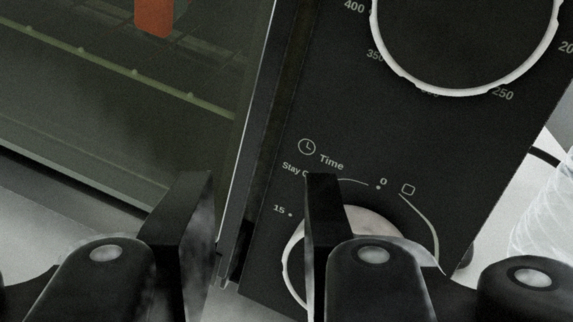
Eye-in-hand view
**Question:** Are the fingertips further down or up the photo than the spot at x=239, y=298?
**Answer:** The fingertips are further up in the photo.

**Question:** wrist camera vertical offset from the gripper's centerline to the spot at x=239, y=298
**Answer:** The gripper's vertical error to the spot at x=239, y=298, expressed in its own frame, is 82 millimetres down.

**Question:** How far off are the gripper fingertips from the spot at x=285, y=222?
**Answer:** Distance from the claw tips to the spot at x=285, y=222 is estimated at 69 millimetres.

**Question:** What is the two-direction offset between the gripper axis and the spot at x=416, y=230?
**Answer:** The planar move that aligns the end effector with the spot at x=416, y=230 is 48 millimetres right and 25 millimetres down.

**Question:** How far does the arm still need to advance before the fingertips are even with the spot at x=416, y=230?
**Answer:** Measured along the approach axis, the fingertips are short of the spot at x=416, y=230 by 46 millimetres.

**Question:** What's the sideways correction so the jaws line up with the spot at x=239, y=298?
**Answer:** The off-center distance of the spot at x=239, y=298 from the gripper centerline is 15 millimetres left.

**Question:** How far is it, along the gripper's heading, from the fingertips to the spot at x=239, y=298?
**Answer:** Along the gripper's pointing direction, the spot at x=239, y=298 lies ahead of the fingertips by 98 millimetres.

